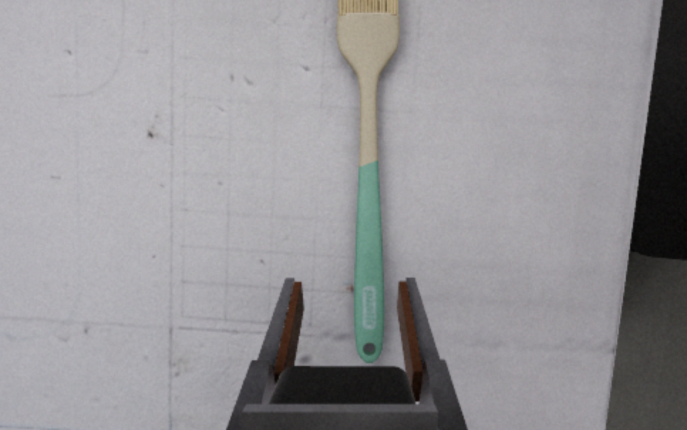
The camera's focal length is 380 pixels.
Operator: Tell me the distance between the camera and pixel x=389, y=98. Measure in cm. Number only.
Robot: 19.9
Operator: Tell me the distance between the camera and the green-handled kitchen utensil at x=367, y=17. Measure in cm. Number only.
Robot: 19.1
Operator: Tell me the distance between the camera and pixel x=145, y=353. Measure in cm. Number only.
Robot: 21.1
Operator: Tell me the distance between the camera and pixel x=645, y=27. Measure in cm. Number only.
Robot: 19.2
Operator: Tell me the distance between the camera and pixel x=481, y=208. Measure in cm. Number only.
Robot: 19.9
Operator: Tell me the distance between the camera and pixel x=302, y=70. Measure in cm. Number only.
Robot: 20.0
